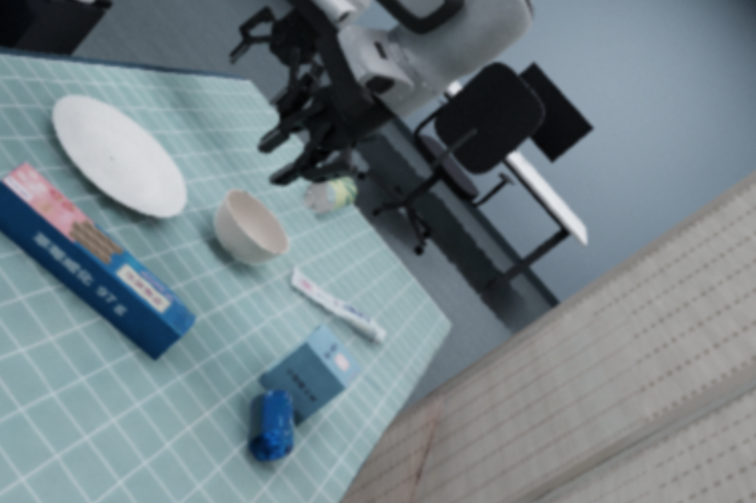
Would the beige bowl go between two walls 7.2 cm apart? No
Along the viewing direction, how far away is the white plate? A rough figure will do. It's about 100 cm away.
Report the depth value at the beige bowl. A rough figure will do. The camera is 99 cm from the beige bowl.
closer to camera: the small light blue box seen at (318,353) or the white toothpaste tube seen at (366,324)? The small light blue box, by the look of it.
